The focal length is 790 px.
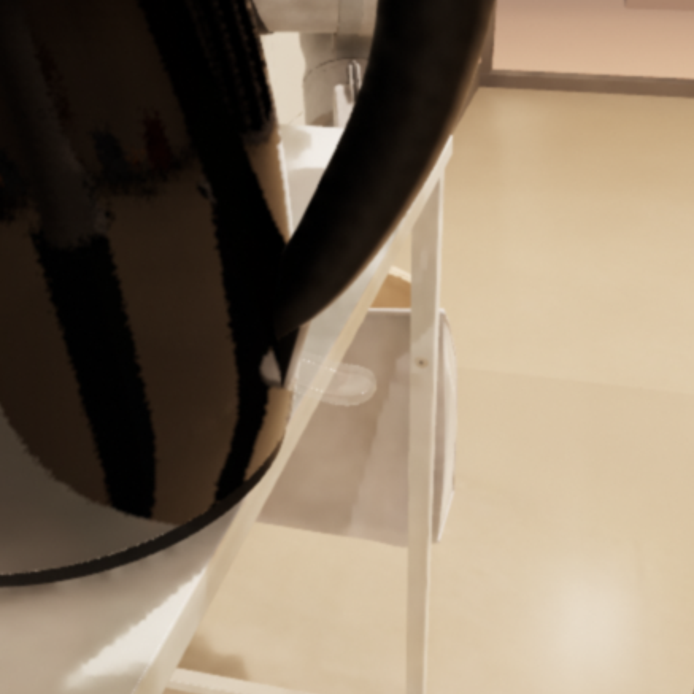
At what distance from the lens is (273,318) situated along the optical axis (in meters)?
0.222

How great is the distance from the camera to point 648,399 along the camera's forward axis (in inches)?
63.10

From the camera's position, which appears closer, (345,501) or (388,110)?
(388,110)

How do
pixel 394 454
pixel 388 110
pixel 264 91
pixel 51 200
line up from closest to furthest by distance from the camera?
pixel 51 200 < pixel 388 110 < pixel 264 91 < pixel 394 454

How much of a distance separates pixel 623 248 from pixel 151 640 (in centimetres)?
224.7

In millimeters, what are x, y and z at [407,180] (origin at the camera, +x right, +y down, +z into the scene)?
(15, -40, 194)

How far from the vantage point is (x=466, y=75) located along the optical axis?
18.2 centimetres

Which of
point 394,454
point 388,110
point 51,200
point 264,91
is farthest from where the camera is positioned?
point 394,454

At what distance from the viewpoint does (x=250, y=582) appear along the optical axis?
3.985 feet

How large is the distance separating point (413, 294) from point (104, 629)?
0.447m

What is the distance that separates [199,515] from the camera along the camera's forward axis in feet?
0.767

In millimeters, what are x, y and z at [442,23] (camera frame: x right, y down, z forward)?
(20, -68, 173)

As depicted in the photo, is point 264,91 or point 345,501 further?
point 345,501

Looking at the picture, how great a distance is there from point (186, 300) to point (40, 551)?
0.251 feet

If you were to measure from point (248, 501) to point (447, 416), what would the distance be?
47.6cm

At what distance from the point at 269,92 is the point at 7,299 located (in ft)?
0.294

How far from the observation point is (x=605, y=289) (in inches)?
80.14

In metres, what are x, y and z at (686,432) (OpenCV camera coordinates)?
(0.665, 0.168, 1.501)

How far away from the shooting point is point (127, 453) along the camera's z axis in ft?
0.642

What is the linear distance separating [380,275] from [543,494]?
1057 millimetres

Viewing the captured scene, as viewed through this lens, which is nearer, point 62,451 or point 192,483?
point 62,451

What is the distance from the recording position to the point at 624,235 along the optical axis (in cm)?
233.3

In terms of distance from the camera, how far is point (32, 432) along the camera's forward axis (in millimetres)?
183
